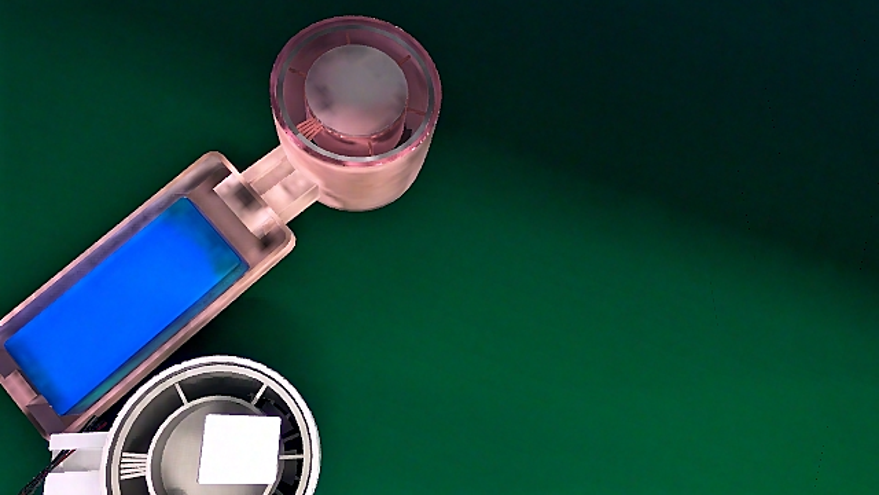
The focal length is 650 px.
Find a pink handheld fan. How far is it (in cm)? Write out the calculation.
Pixel: (181, 237)
Endpoints: (31, 422), (420, 45)
Span in pixels = sqrt((420 - 31)^2 + (422 - 45)^2) = 542 px
Physical span: about 19.5 cm
Distance = focal length * physical span / span in pixels = 650 * 19.5 / 542 = 23.4 cm
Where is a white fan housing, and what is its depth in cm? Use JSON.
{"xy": [161, 432], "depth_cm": 19.2}
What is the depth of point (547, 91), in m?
0.308
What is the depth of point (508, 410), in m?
0.259
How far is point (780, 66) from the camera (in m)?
0.332
